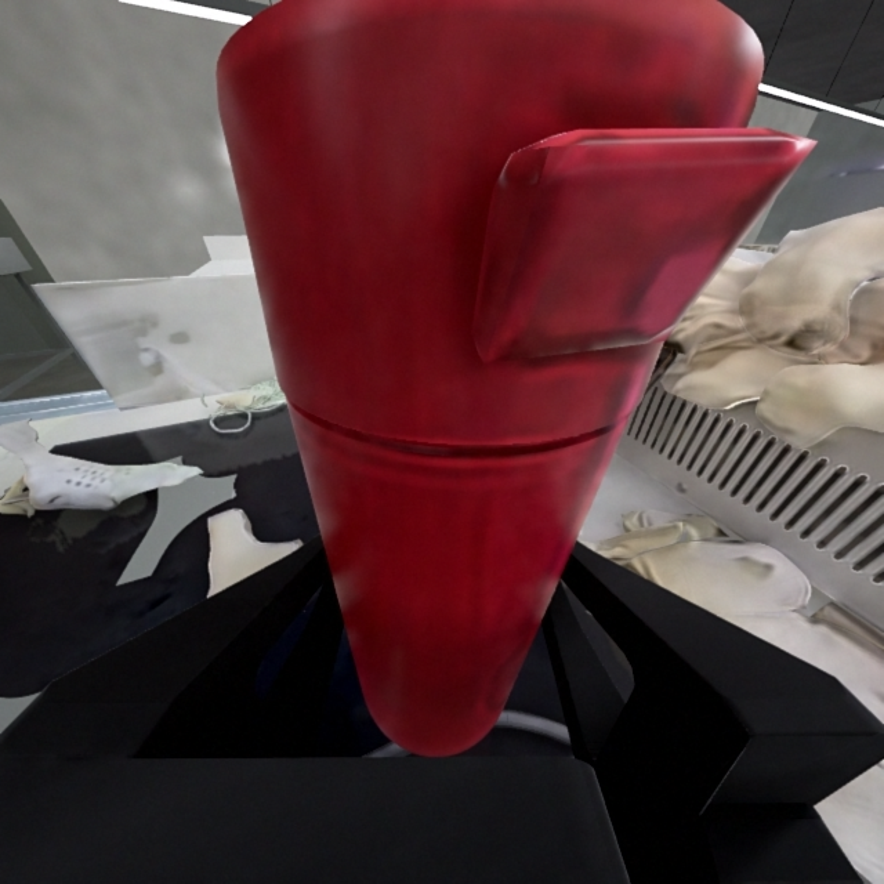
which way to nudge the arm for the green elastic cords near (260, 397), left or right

left

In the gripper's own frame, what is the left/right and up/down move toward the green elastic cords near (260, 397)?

24.6 cm left, 5.1 cm down

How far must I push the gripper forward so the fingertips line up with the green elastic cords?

31.2 cm

